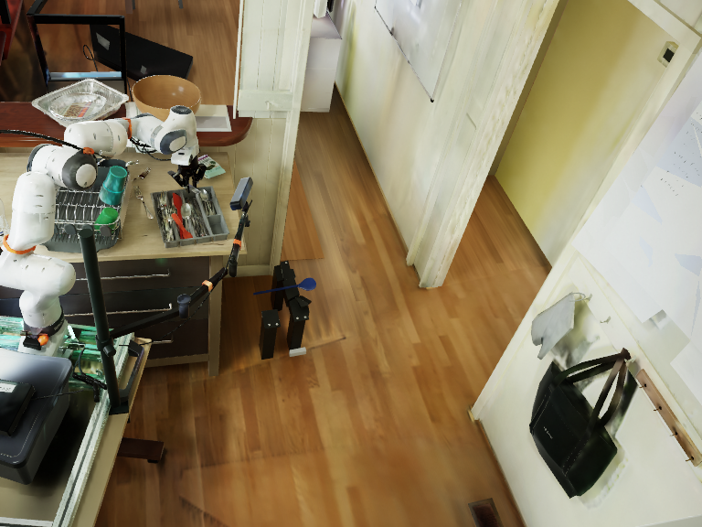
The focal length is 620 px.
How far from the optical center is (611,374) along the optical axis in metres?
2.15

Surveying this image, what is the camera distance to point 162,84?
9.000ft

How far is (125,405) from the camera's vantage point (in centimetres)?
198.8

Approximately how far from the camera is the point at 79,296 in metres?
2.49

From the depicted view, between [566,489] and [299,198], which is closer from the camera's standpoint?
[566,489]

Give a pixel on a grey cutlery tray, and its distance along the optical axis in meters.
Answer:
(218, 229), 2.528 meters

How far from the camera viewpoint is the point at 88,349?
2.08 meters

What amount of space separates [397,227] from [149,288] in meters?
1.97

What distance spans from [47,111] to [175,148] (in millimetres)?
878

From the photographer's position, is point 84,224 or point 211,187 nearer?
point 84,224

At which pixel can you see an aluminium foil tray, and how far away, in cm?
[111,108], 260.4 cm

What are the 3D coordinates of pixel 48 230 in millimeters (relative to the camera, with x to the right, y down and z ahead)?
(-869, -96, 1781)

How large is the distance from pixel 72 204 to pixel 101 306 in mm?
983

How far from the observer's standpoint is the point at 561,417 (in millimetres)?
2362

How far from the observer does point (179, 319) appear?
2743 mm

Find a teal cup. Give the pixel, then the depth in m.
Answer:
[117,182], 2.384 m

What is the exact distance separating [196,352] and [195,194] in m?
0.78

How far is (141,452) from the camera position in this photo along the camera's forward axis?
2.64m

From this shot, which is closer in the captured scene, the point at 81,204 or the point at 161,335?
the point at 81,204

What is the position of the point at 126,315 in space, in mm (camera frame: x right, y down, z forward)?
(-956, 220, 2638)
